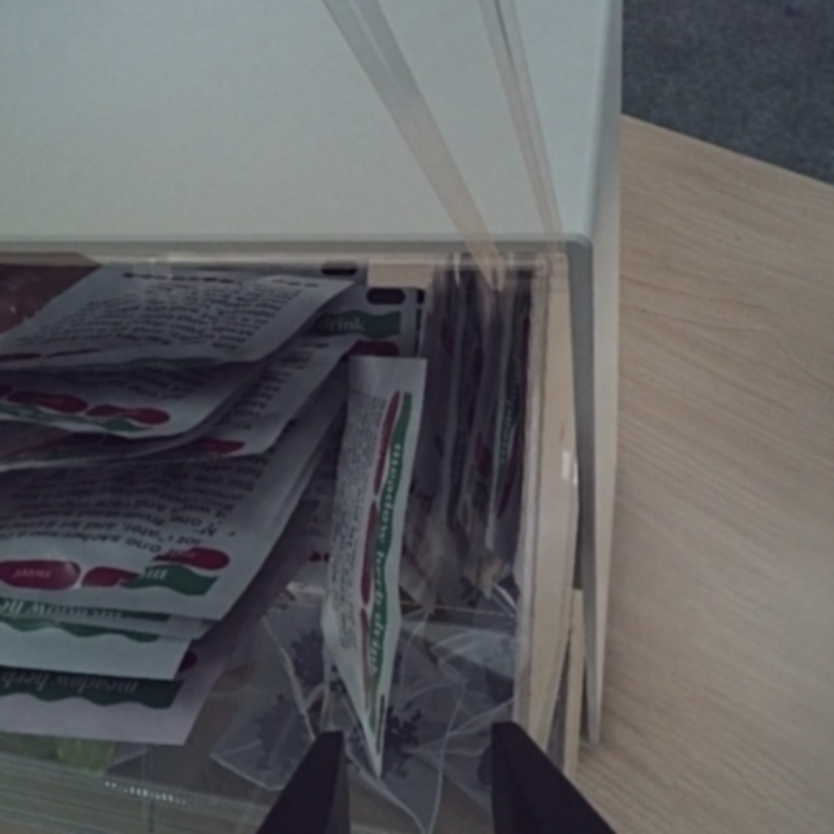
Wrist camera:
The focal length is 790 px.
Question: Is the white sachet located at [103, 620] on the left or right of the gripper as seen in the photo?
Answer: Left.

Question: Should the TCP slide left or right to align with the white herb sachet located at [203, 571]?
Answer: Left.

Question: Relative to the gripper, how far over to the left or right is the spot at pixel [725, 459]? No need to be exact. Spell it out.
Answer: Right fourteen centimetres.

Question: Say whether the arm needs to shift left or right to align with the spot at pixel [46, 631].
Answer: Left.

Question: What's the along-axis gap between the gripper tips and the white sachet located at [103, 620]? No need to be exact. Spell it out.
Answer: Four centimetres.

